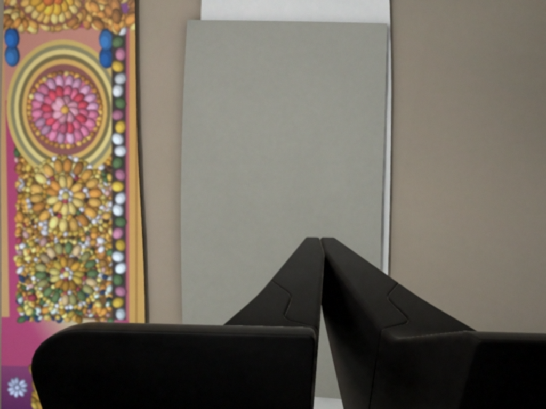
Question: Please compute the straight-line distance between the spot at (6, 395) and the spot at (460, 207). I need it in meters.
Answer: I'd say 0.353 m.

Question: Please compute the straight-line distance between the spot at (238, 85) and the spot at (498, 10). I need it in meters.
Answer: I'd say 0.183 m.

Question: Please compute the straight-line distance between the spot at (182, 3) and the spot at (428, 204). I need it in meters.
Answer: I'd say 0.220 m.

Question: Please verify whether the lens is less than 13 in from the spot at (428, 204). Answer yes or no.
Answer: Yes.

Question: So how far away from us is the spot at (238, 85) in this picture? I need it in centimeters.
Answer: About 24.9 cm from the camera.

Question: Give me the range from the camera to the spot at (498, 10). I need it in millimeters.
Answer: Roughly 247 mm from the viewpoint.

